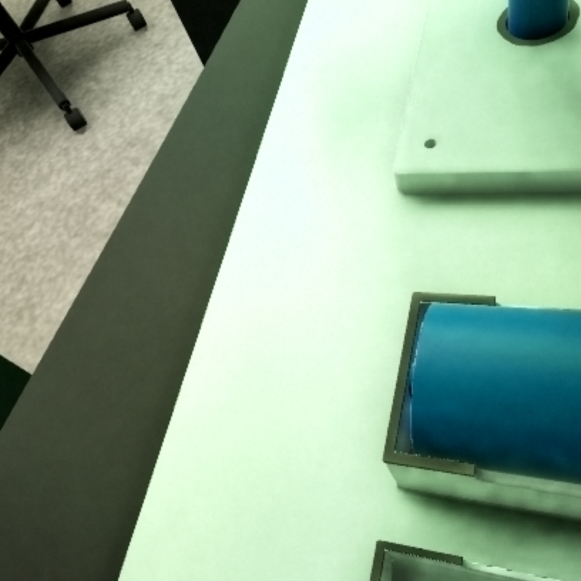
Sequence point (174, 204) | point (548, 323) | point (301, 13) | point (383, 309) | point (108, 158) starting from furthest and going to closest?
point (108, 158), point (301, 13), point (174, 204), point (383, 309), point (548, 323)

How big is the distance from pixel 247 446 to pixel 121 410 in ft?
0.146

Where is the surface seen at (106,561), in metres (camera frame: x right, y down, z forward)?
(-0.047, 0.069, 0.154)

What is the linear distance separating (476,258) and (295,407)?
6.0cm

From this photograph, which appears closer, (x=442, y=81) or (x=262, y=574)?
(x=262, y=574)

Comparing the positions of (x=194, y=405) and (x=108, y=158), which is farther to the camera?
(x=108, y=158)

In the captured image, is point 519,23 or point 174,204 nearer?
point 519,23

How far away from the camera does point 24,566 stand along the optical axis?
0.160 m

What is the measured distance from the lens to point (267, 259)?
18.2 cm

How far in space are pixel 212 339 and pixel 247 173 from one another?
0.216ft

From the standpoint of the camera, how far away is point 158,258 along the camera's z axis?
20.3 centimetres

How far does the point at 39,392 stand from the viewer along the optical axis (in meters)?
0.189

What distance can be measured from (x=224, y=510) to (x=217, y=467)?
0.036ft

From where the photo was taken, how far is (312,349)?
16.2 centimetres

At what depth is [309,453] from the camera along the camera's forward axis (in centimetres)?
14.7

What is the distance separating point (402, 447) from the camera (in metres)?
0.128

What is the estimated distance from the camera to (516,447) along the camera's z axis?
0.111 m

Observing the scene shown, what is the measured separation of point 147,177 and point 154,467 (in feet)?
0.353

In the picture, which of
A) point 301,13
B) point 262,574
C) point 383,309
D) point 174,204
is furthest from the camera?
point 301,13

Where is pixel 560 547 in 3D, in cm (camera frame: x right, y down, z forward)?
(5.4, 5.1, 12.2)

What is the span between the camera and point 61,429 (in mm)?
179

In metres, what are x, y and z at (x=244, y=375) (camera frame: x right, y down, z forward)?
(-0.012, 0.023, 0.164)

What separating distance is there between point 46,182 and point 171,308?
1.628m
